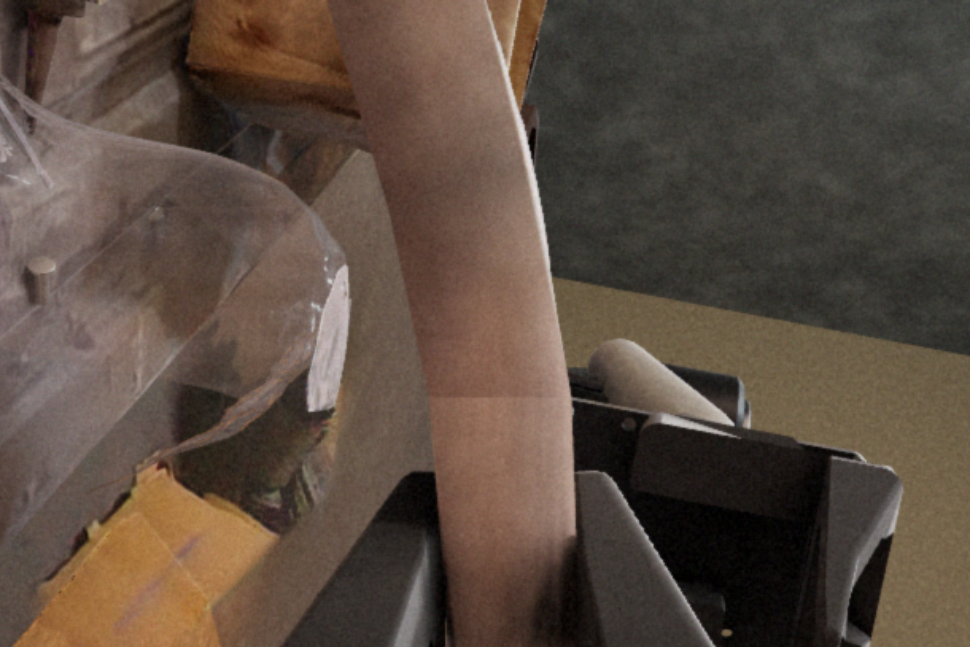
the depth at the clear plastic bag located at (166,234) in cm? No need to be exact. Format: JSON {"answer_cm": 45}
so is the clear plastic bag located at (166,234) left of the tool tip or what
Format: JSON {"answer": true}
